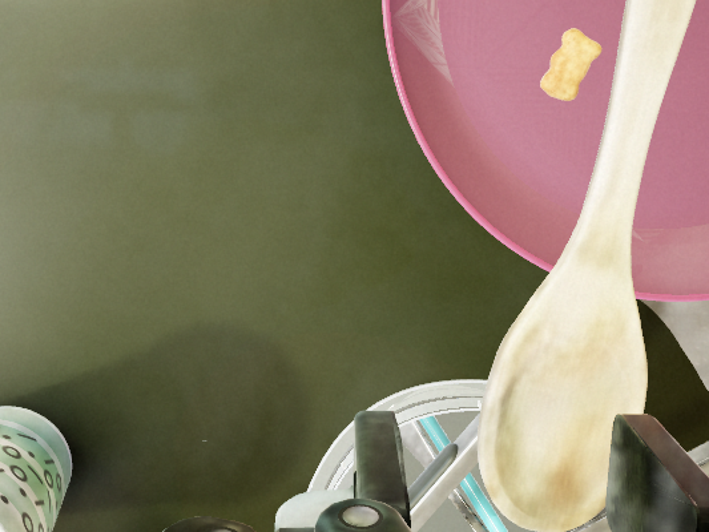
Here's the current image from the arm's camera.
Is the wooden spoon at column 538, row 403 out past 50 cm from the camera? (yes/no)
No.
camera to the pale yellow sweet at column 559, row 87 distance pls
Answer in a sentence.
Seen from the camera, the pale yellow sweet at column 559, row 87 lies at a depth of 27.6 cm.
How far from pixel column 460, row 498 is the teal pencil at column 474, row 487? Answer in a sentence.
Pixel column 460, row 498 lies at a distance from the teal pencil at column 474, row 487 of about 0.9 cm.
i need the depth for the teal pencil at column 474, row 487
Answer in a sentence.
Seen from the camera, the teal pencil at column 474, row 487 lies at a depth of 41.9 cm.
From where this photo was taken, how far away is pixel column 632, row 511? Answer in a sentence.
From where the picture was taken, pixel column 632, row 511 is about 15.4 cm away.
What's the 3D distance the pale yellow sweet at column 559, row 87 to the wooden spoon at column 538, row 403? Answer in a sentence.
The segment joining the pale yellow sweet at column 559, row 87 and the wooden spoon at column 538, row 403 has a length of 9.7 cm.
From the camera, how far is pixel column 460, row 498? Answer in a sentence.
In camera coordinates, pixel column 460, row 498 has a depth of 42.2 cm.
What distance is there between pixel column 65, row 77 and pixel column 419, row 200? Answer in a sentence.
A straight line from pixel column 65, row 77 to pixel column 419, row 200 would be 17.1 cm long.
